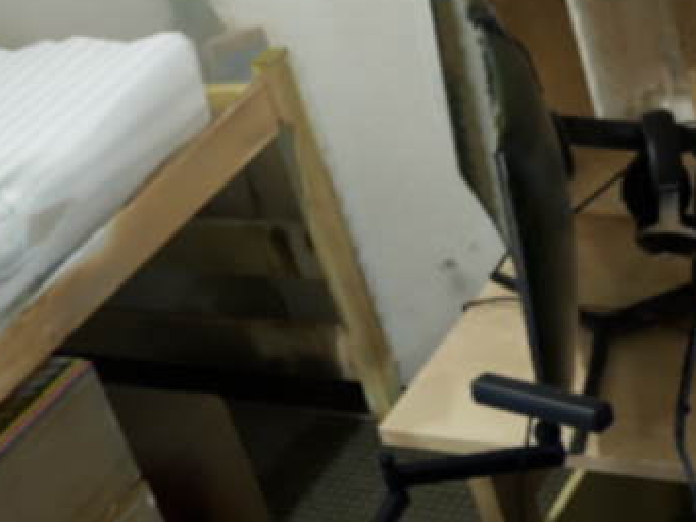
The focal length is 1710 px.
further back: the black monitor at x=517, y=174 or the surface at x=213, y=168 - The surface at x=213, y=168.
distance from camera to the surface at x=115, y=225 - 9.8 feet.
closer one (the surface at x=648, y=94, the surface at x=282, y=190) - The surface at x=648, y=94.
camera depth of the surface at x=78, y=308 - 9.6 feet.
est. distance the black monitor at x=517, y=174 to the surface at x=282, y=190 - 5.4 feet.
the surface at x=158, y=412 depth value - 11.4 feet.
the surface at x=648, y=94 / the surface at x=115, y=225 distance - 3.2 feet.
